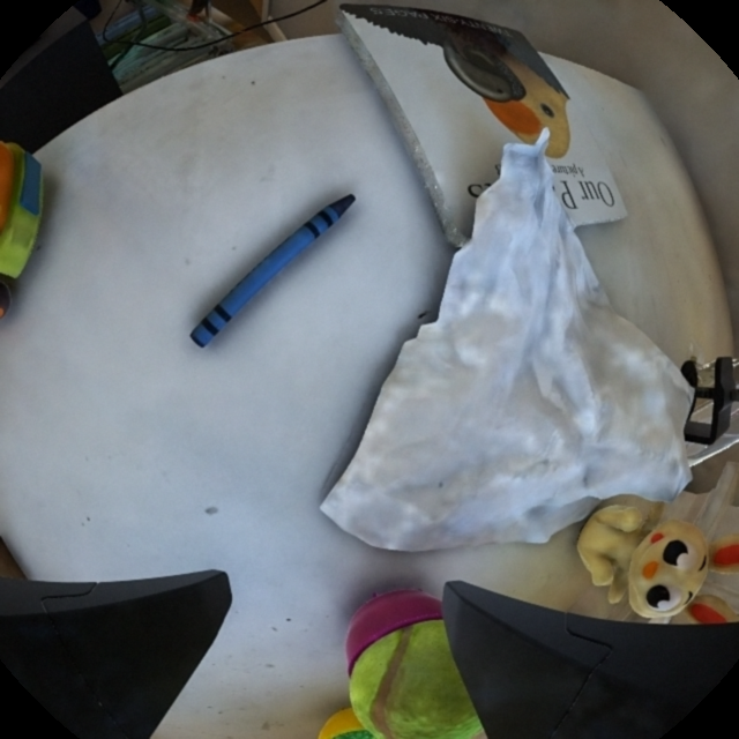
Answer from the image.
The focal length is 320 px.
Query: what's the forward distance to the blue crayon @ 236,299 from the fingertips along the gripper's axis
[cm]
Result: around 3.8 cm
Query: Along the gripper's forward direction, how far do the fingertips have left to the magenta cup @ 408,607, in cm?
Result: around 4.5 cm
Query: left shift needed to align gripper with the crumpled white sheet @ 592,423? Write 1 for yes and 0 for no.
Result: 0
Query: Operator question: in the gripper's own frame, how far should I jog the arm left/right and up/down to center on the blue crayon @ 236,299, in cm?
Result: left: 3.9 cm, up: 8.3 cm
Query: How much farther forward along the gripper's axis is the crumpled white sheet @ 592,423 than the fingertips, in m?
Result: around 0.059 m
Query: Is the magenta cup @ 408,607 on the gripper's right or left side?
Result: right
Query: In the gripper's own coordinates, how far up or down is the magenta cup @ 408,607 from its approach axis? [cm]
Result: down: 4.2 cm
